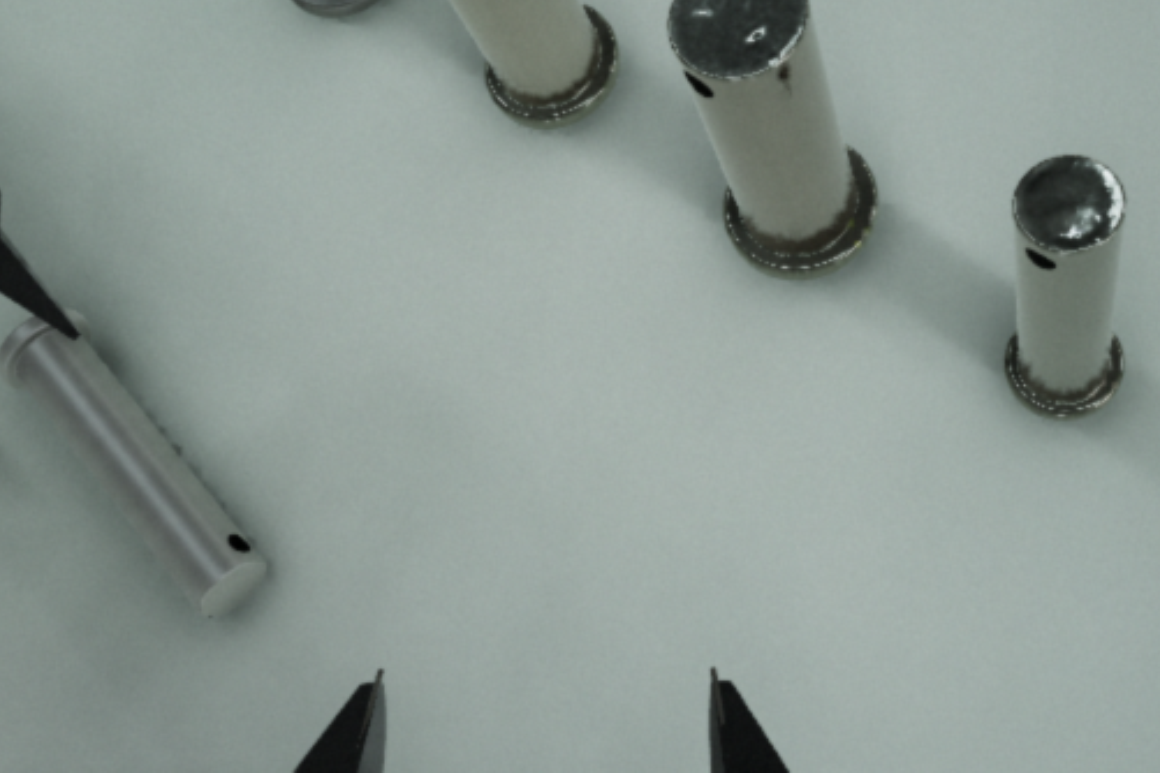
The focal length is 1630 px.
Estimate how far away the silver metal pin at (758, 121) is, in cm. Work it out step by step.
Real span ~ 1.9 cm
Edges: (710, 138), (833, 97)
Span in the image = sqrt((833 - 710)**2 + (138 - 97)**2) = 130 px
Distance from the camera = focal length * real span / span in the image = 1630 * 1.9 / 130 = 23.8 cm
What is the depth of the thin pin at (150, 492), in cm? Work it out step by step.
Real span ~ 6.5 cm
Edges: (23, 322), (236, 606)
Span in the image = sqrt((236 - 23)**2 + (606 - 322)**2) = 355 px
Distance from the camera = focal length * real span / span in the image = 1630 * 6.5 / 355 = 29.8 cm
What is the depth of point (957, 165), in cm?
27.5
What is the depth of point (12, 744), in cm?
28.6
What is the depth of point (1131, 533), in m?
0.248
